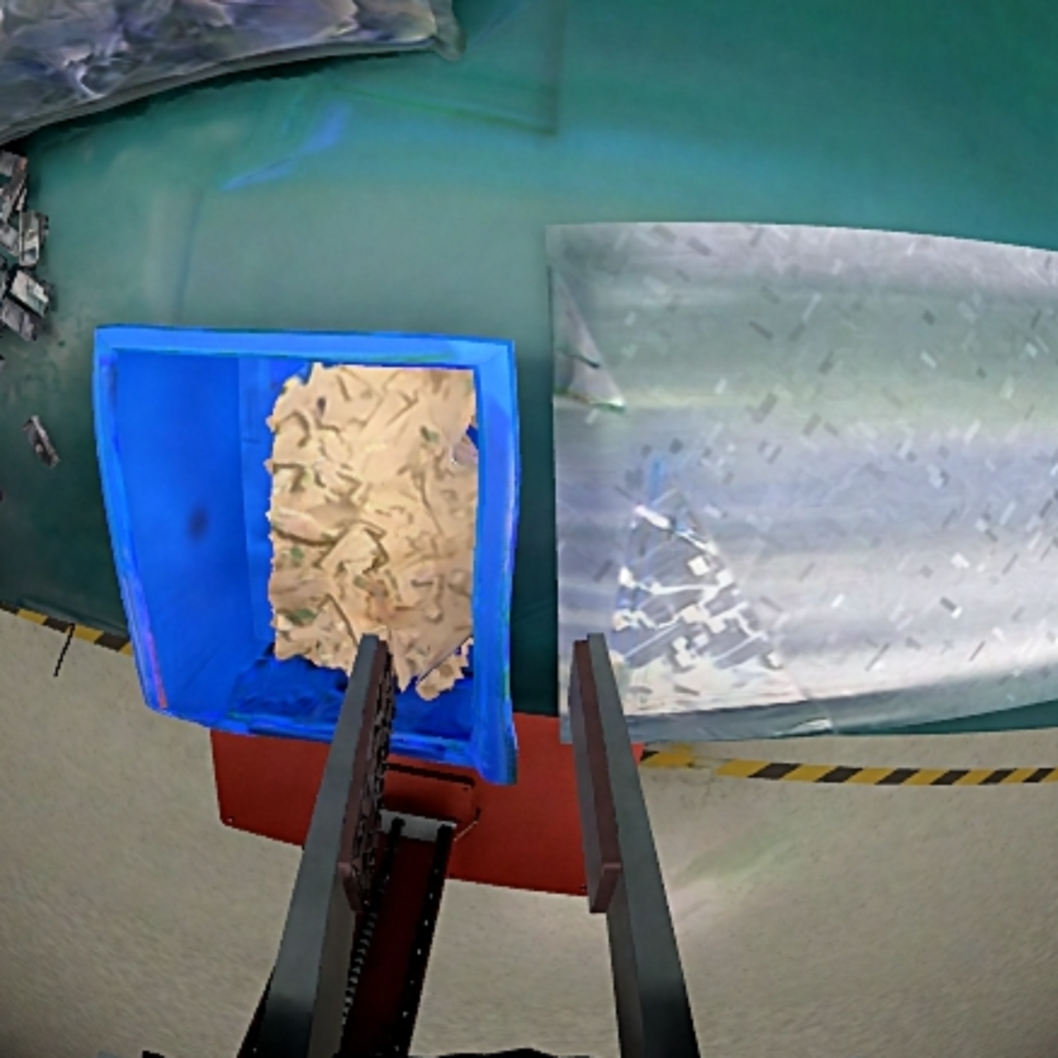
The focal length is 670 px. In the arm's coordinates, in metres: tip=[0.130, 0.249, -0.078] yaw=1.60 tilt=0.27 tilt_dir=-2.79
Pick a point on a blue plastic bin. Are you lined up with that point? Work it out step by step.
Blue plastic bin: pixel (216, 675)
Spot straight below the gripper: (488, 644)
Error right in the picture ≈ -0.096 m
Error up in the picture ≈ -0.039 m
Picture right, in the arm's axes = (cos(yaw), sin(yaw)) = (cos(1.60), sin(1.60)) = (-0.029, 1.000)
Picture up, in the arm's axes = (-sin(yaw), cos(yaw)) = (-1.000, -0.029)
Move = error right · picture right + error up · picture up = -0.096 · (-0.029, 1.000) + (-0.039) · (-1.000, -0.029) = (0.042, -0.095) m
New position = tip + move = (0.130, 0.249) + (0.042, -0.095) = (0.172, 0.154) m
Length of the move = √(0.042² + (-0.095)²) = 0.104 m
Lined up (within 0.02 m)? 0.104 ≥ 0.02, so no
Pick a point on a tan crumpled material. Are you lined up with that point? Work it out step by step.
Tan crumpled material: pixel (380, 525)
Spot straight below the gripper: (488, 644)
Error right in the picture ≈ -0.040 m
Error up in the picture ≈ 0.009 m
Picture right, in the arm's axes = (cos(yaw), sin(yaw)) = (cos(1.60), sin(1.60)) = (-0.029, 1.000)
Picture up, in the arm's axes = (-sin(yaw), cos(yaw)) = (-1.000, -0.029)
Move = error right · picture right + error up · picture up = -0.040 · (-0.029, 1.000) + 0.009 · (-1.000, -0.029) = (-0.008, -0.040) m
New position = tip + move = (0.130, 0.249) + (-0.008, -0.040) = (0.122, 0.209) m
Length of the move = √((-0.008)² + (-0.040)²) = 0.041 m
Lined up (within 0.02 m)? 0.041 ≥ 0.02, so no
